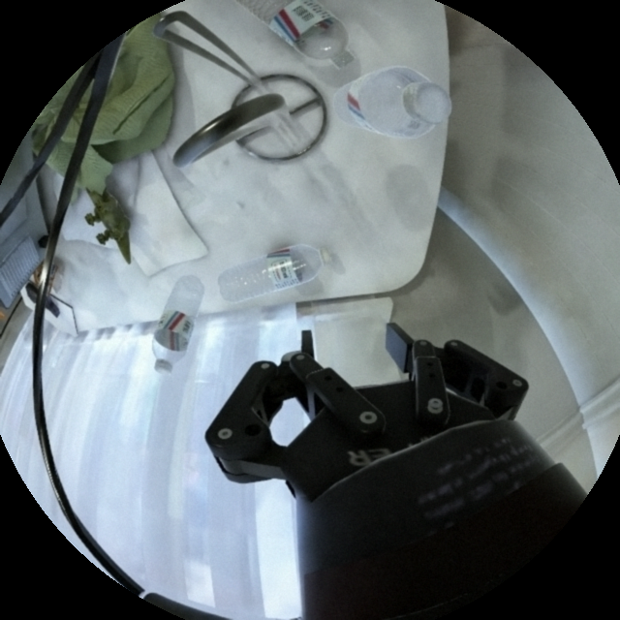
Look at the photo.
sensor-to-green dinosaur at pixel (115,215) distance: 0.252 metres
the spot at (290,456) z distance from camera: 0.062 metres
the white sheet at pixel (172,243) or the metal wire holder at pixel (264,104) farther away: The white sheet
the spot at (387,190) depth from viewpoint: 0.308 metres
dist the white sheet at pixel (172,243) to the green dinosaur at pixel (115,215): 0.119 metres
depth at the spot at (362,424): 0.065 metres
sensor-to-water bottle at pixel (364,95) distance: 0.110 metres
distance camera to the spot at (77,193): 0.211 metres
